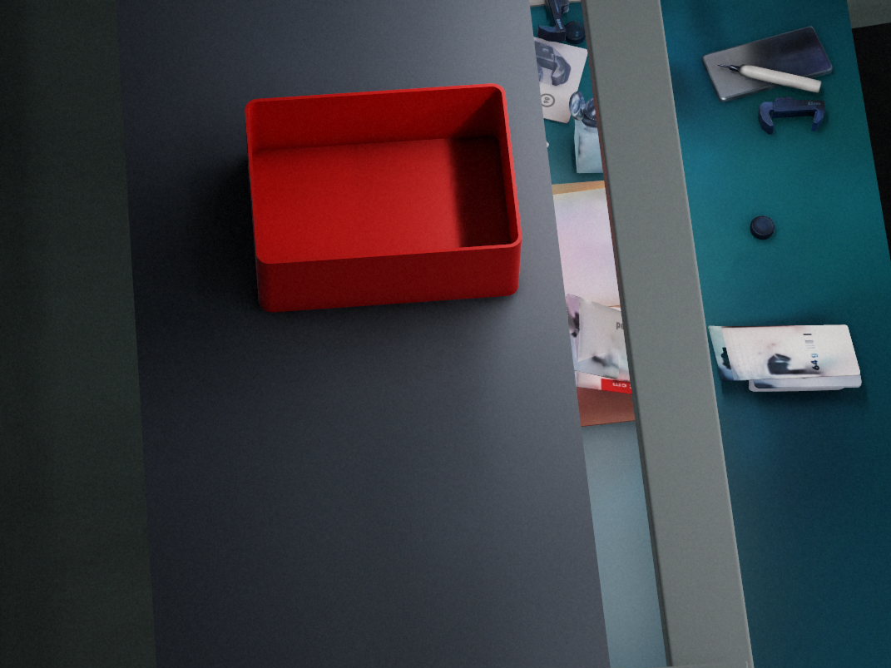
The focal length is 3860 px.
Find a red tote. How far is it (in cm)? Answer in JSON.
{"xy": [444, 205], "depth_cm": 449.8}
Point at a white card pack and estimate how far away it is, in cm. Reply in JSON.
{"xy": [747, 348], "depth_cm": 489.3}
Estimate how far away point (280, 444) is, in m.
4.347
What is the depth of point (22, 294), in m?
5.770
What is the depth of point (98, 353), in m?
5.728
